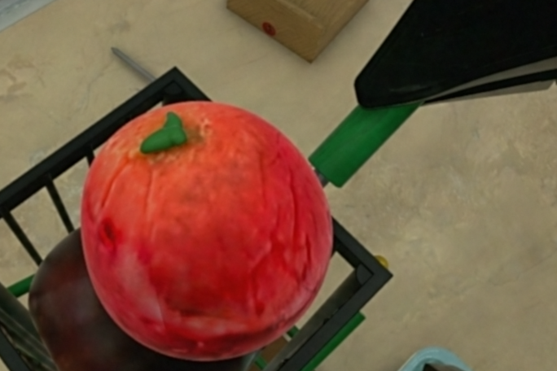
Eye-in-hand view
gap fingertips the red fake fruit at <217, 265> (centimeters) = 2.3
